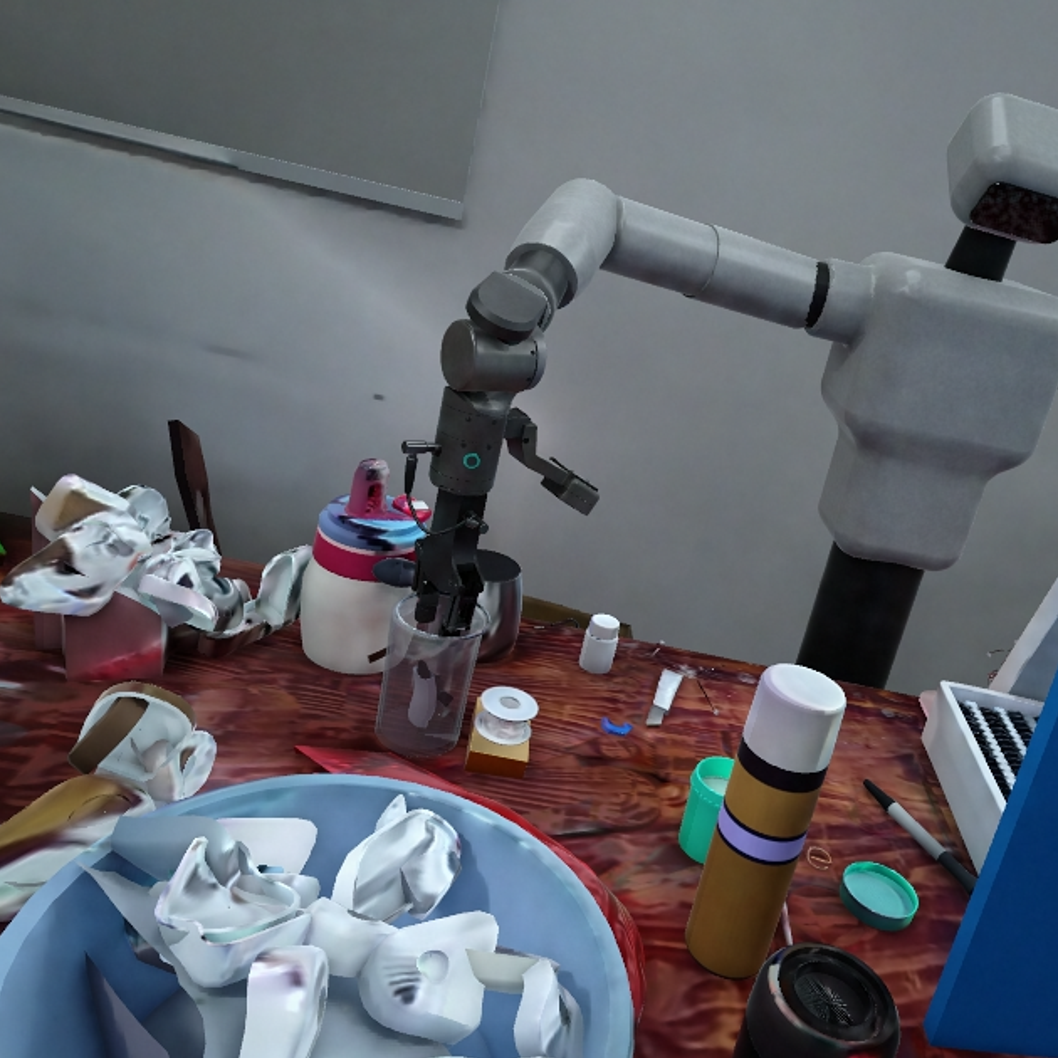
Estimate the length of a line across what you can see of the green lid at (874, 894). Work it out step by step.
True size ≈ 6.6 cm
Opposite edges: (841, 878), (913, 914)
Apparent size = √((913 − 841)² + (914 − 878)²) = 80 px
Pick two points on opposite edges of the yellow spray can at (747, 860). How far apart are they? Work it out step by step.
True size ≈ 6.4 cm
Opposite edges: (709, 848), (792, 874)
Apparent size = √((792 − 709)² + (874 − 848)²) = 87 px
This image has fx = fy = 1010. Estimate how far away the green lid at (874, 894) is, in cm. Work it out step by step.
Distance = focal length × true size ÷ apparent size = 1010 × 6.6 ÷ 80 = 83.3 cm
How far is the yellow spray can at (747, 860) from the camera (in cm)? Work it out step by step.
Distance = focal length × true size ÷ apparent size = 1010 × 6.4 ÷ 87 = 74.3 cm
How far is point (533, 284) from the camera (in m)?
0.894
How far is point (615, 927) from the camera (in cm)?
71.8
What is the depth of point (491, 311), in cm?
79.3
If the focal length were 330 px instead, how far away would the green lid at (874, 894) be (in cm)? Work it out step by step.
Distance = focal length × true size ÷ apparent size = 330 × 6.6 ÷ 80 = 27.2 cm
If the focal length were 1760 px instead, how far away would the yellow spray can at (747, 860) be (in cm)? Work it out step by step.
Distance = focal length × true size ÷ apparent size = 1760 × 6.4 ÷ 87 = 129.5 cm
